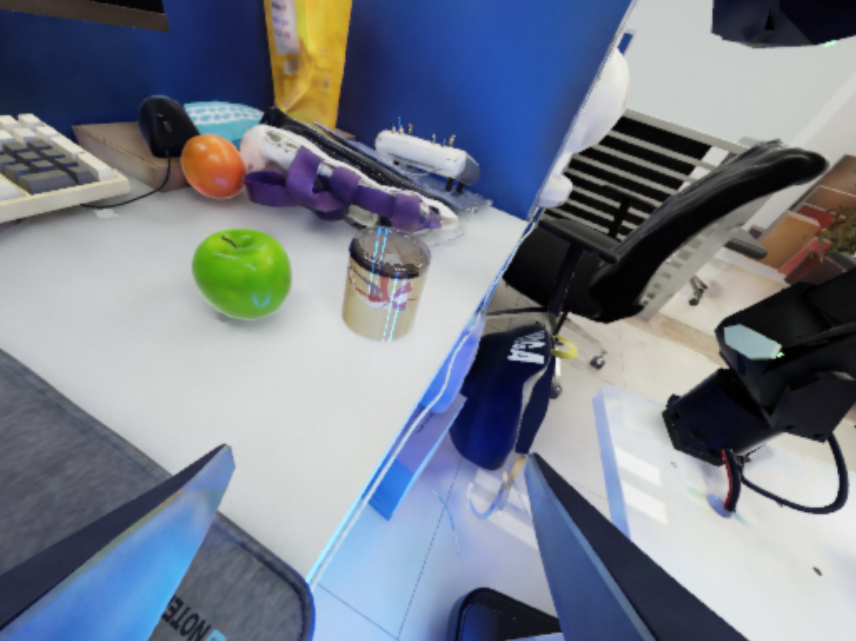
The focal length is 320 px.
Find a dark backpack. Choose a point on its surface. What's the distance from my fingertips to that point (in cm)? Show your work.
Where the fingertips would meet: at (377, 460), depth ≈ 9.6 cm
Dark backpack: at (499, 371), depth ≈ 82.7 cm
Forward = object depth - fingertip depth = 82.7 - 9.6 = 73.1 cm
Right of the fingertips ≈ 22.7 cm
Down from the fingertips ≈ 8.7 cm
Straight-line distance = √(forward² + right² + down²) = √(73.1² + 22.7² + 8.7²) = 77.0 cm
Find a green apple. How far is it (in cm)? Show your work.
Location: (242, 291)
Edges: (241, 228), (241, 318)
Apparent size = 318 - 228 = 90 px
Real size ≈ 8.0 cm
Depth = focal length × real size / apparent size = 320 × 8.0 / 90 = 28.4 cm
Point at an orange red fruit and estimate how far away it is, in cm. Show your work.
Location: (222, 176)
Edges: (193, 187), (234, 146)
Apparent size = √((234 - 193)² + (187 - 146)²) = 58 px
Real size ≈ 7.5 cm
Depth = focal length × real size / apparent size = 320 × 7.5 / 58 = 41.4 cm
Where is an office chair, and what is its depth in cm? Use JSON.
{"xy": [544, 267], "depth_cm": 115.8}
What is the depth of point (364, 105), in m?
0.691
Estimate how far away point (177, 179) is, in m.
0.432
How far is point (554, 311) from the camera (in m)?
1.033
